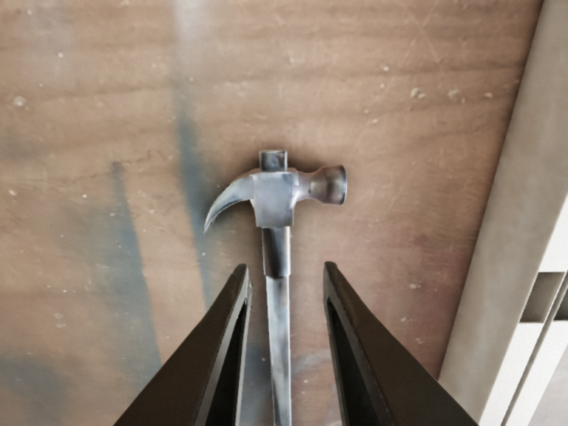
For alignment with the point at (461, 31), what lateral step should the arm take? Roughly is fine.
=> 10 cm to the right
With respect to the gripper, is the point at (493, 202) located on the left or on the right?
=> right
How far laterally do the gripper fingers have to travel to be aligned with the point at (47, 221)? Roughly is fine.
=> 18 cm to the left
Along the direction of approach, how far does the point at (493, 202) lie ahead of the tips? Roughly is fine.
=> 6 cm
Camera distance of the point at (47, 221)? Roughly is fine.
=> 16 cm
